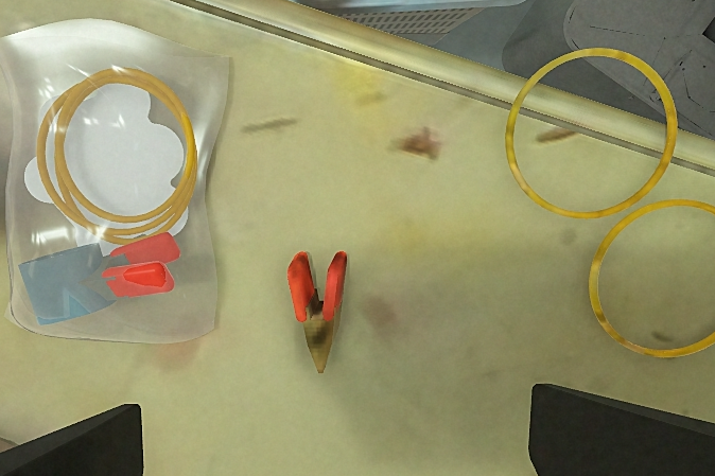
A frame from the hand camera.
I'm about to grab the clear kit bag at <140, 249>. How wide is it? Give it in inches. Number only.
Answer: 2.1
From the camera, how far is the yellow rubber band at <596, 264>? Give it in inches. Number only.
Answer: 4.5
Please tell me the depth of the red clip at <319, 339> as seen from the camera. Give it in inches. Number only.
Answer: 4.4
